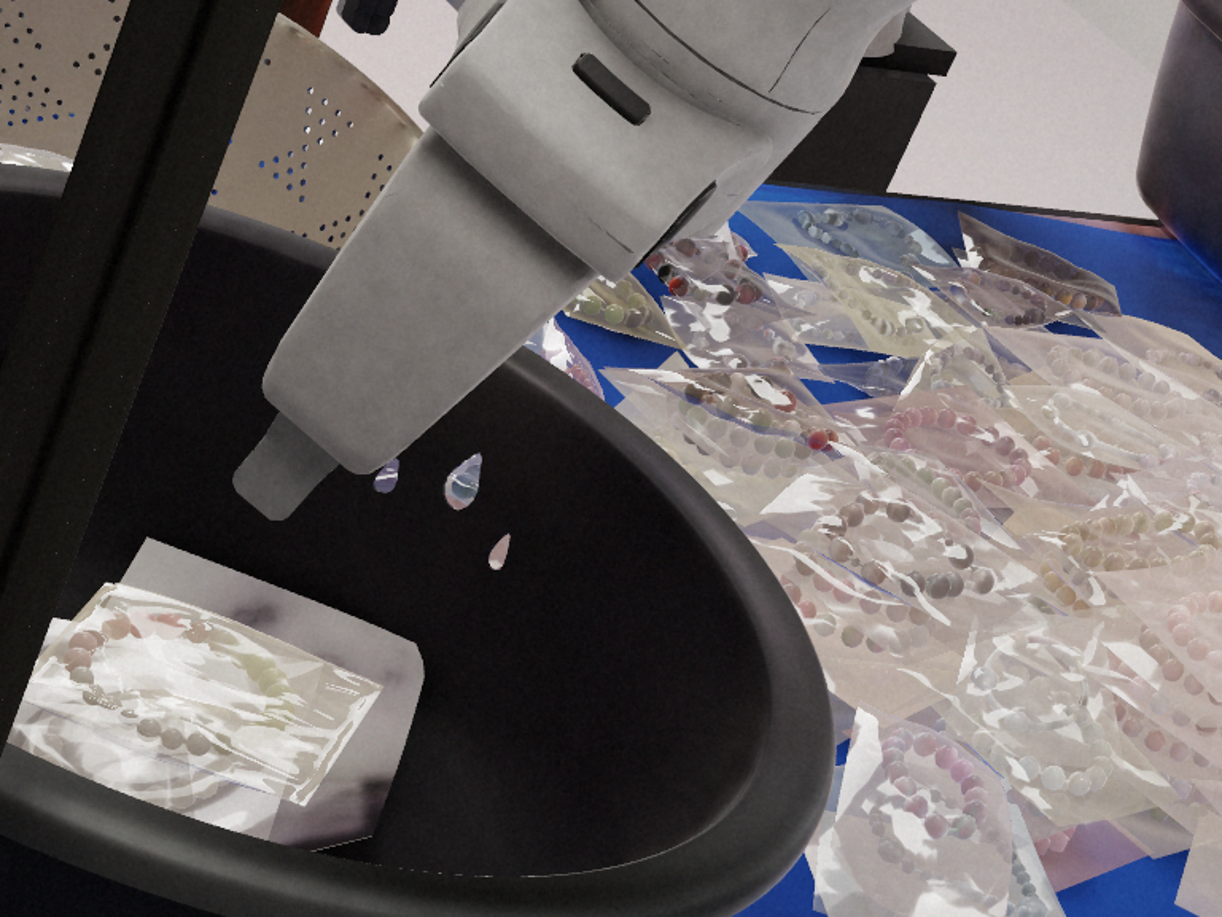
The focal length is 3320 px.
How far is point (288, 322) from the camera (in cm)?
104.7
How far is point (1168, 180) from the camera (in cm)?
172.1
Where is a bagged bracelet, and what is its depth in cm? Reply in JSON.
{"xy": [1149, 448], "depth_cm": 133.4}
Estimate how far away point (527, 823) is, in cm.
99.8
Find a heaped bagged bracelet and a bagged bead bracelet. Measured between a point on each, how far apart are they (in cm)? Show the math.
Heaped bagged bracelet: pixel (955, 855), depth ≈ 102.6 cm
Bagged bead bracelet: pixel (887, 317), depth ≈ 142.7 cm
Offset across the image ≈ 18.4 cm
Depth offset = 142.7 - 102.6 = 40.1 cm
Total distance = √(offset across the image² + depth offset²) = √(18.4² + 40.1²) = 44.1 cm
